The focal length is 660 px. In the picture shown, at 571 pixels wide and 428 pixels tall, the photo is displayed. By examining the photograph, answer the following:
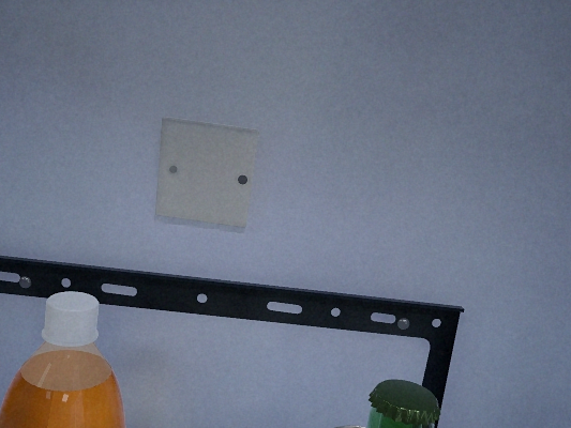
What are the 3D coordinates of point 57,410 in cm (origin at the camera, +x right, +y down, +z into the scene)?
(-11.2, 9.7, 32.6)

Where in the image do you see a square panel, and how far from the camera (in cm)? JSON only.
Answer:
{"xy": [190, 185], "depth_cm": 57.3}

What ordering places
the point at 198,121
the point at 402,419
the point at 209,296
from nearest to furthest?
the point at 402,419
the point at 198,121
the point at 209,296

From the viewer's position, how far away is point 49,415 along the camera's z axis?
1.067 ft

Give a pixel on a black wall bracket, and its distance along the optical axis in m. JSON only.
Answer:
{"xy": [92, 278], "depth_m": 0.597}

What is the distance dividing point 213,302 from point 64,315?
0.918ft

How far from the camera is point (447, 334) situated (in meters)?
0.615

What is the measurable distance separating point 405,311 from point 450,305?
0.137 feet

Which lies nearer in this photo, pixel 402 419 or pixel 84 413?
pixel 402 419

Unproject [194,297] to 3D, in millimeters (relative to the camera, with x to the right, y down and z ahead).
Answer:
(-83, 77, 603)

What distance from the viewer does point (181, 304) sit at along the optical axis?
23.78 inches

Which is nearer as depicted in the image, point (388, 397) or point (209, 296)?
point (388, 397)

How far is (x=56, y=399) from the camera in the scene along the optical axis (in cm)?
32.7

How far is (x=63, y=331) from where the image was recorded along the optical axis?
33.1 cm

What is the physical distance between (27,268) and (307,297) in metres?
0.254

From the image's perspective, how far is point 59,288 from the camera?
599 millimetres

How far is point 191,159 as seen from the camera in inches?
22.34

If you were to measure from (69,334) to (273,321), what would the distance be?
0.296m

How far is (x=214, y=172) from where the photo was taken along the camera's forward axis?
570mm
